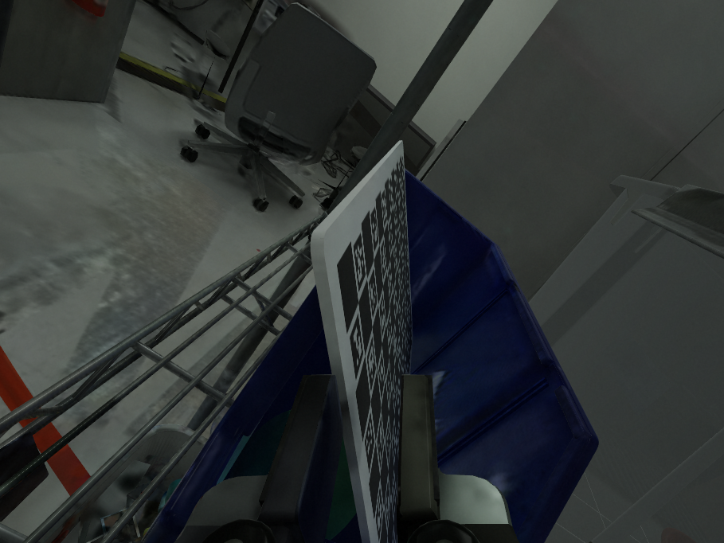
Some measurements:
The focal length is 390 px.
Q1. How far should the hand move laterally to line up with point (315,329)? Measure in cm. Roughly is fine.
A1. 2 cm to the left

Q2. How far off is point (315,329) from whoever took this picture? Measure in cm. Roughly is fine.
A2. about 14 cm

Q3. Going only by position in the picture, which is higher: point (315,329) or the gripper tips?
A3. point (315,329)

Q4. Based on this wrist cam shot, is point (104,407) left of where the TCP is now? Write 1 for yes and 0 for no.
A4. 1

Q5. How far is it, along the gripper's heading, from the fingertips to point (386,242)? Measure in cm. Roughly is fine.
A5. about 12 cm

